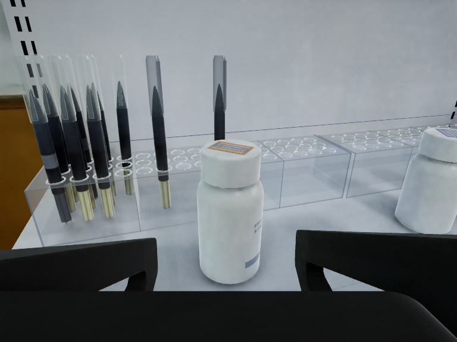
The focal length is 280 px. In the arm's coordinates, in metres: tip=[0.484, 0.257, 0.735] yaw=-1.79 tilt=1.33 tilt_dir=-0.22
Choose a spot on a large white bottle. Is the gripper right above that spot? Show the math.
Large white bottle: pixel (228, 195)
Spot straight below the gripper: below the image
Offset right in the image: about 0.001 m
Offset up in the image: about 0.065 m
Image right, in the arm's axes = (cos(yaw), sin(yaw)) = (cos(-1.79), sin(-1.79)) = (-0.217, -0.976)
Image up, in the arm's axes = (-sin(yaw), cos(yaw)) = (0.976, -0.217)
Move = offset right * image right + offset up * image up = 0.001 * (-0.217, -0.976) + 0.065 * (0.976, -0.217) = (0.063, -0.015) m
New position = tip + move = (0.484, 0.257) + (0.063, -0.015) = (0.547, 0.242) m
Distance to move = sqrt(0.063^2 + (-0.015)^2) = 0.065 m
Lined up (within 0.02 m)? 0.065 >= 0.02, so no
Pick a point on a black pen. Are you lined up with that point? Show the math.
Black pen: pixel (103, 170)
Spot straight below the gripper: below the image
Offset right in the image: about -0.102 m
Offset up in the image: about 0.128 m
Image right, in the arm's axes = (cos(yaw), sin(yaw)) = (cos(-1.79), sin(-1.79)) = (-0.217, -0.976)
Image up, in the arm's axes = (-sin(yaw), cos(yaw)) = (0.976, -0.217)
Move = offset right * image right + offset up * image up = -0.102 * (-0.217, -0.976) + 0.128 * (0.976, -0.217) = (0.147, 0.072) m
New position = tip + move = (0.484, 0.257) + (0.147, 0.072) = (0.631, 0.329) m
Distance to move = sqrt(0.147^2 + 0.072^2) = 0.164 m
Lined up (within 0.02 m)? 0.164 >= 0.02, so no
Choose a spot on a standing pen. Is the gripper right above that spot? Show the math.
Standing pen: pixel (47, 143)
Spot straight below the gripper: below the image
Offset right in the image: about -0.137 m
Offset up in the image: about 0.118 m
Image right, in the arm's axes = (cos(yaw), sin(yaw)) = (cos(-1.79), sin(-1.79)) = (-0.217, -0.976)
Image up, in the arm's axes = (-sin(yaw), cos(yaw)) = (0.976, -0.217)
Move = offset right * image right + offset up * image up = -0.137 * (-0.217, -0.976) + 0.118 * (0.976, -0.217) = (0.145, 0.108) m
New position = tip + move = (0.484, 0.257) + (0.145, 0.108) = (0.629, 0.365) m
Distance to move = sqrt(0.145^2 + 0.108^2) = 0.181 m
Lined up (within 0.02 m)? 0.181 >= 0.02, so no
